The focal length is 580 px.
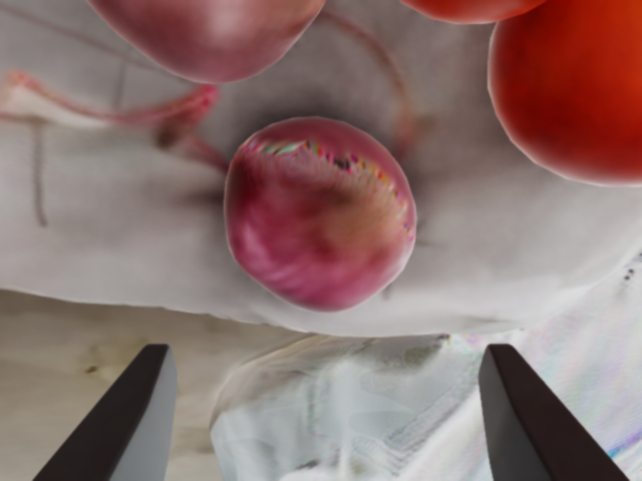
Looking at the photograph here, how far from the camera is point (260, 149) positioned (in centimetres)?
11.4

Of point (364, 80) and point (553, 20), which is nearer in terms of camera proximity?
point (553, 20)

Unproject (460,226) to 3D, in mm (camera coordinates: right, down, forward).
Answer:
(37, -4, 152)

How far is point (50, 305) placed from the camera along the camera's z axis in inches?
7.31

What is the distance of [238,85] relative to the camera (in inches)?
4.85

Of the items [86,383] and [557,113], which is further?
[86,383]

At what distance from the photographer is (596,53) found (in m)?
0.083

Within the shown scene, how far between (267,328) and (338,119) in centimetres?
11.0

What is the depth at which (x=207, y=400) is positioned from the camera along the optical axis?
10.52 inches

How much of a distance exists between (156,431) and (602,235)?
0.443 feet

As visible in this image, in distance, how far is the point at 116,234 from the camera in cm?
15.0

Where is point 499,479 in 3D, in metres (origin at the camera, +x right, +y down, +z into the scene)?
(0.029, 0.039, 0.096)

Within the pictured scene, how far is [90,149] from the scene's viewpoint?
131 mm

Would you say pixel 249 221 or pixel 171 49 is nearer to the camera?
pixel 171 49

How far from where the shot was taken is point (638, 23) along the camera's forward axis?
80mm

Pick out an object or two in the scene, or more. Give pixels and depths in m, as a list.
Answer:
- onion (339,193): 0.115 m

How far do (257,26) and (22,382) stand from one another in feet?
0.679
